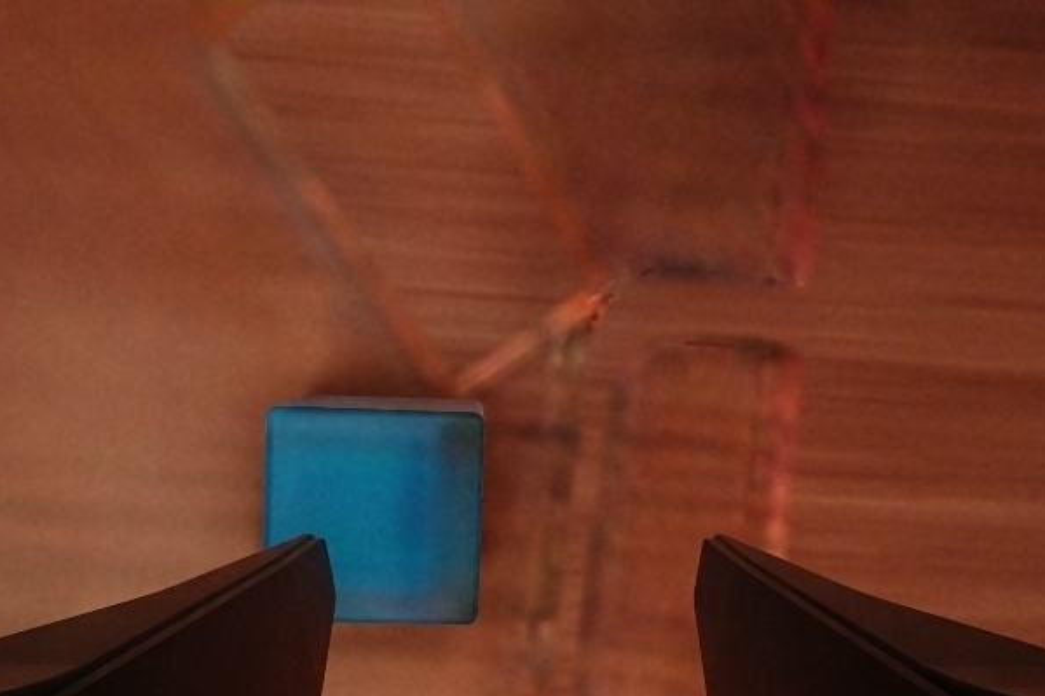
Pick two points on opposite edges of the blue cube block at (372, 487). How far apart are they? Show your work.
Real span ≈ 3.4 cm
Opposite edges: (368, 622), (376, 396)
Span in pixels = √((376 - 368)² + (622 - 396)²) = 226 px
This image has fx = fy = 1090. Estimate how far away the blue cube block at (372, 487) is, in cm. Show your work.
Distance from the camera = focal length · real span / span in pixels = 1090 · 3.4 / 226 = 16.4 cm
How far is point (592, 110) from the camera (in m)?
0.18
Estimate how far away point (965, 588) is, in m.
0.19
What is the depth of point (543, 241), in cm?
18.4
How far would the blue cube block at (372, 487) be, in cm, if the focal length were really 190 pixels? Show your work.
Distance from the camera = focal length · real span / span in pixels = 190 · 3.4 / 226 = 2.9 cm
